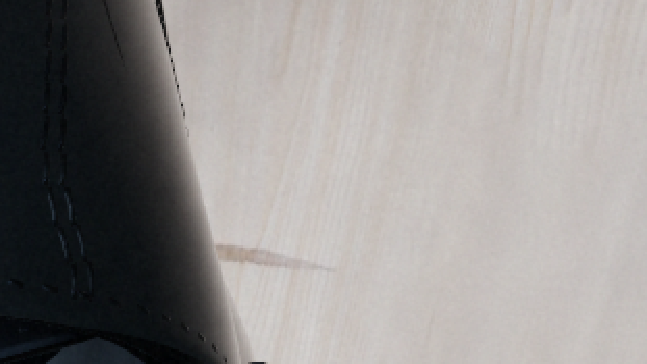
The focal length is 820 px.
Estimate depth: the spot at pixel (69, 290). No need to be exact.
6 cm
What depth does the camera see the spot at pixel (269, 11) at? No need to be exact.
36 cm
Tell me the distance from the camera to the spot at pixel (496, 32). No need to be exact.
38 cm
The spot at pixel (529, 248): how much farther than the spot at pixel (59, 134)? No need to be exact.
36 cm
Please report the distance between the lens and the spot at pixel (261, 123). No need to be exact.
38 cm
